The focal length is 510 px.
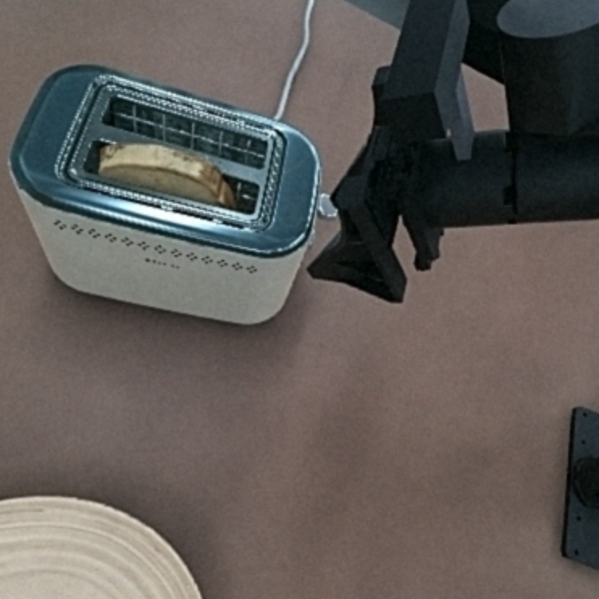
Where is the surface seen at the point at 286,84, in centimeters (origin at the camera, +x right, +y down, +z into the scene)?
(-1.4, -31.2, 78.5)

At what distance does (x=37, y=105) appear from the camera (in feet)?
1.56

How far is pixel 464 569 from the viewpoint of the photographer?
535 millimetres

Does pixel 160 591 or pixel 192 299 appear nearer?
pixel 160 591

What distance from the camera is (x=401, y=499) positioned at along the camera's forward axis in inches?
21.92

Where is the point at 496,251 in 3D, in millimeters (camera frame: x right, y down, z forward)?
(300, -74, 750)

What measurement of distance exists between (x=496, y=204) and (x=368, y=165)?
0.08 meters

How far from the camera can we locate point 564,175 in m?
0.26

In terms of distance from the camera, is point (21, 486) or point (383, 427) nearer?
point (21, 486)

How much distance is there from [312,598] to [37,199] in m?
0.44

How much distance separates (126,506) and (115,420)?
0.09 metres

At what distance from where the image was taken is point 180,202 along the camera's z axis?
0.46m

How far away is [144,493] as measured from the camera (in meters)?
0.52

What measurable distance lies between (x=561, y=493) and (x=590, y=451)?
7.1 centimetres

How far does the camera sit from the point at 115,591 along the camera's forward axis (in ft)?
1.50

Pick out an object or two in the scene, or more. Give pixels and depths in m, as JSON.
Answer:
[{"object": "bread slice", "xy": [171, 162], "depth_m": 0.437}]

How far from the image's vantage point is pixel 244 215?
470 mm

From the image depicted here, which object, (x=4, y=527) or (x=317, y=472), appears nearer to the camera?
(x=4, y=527)
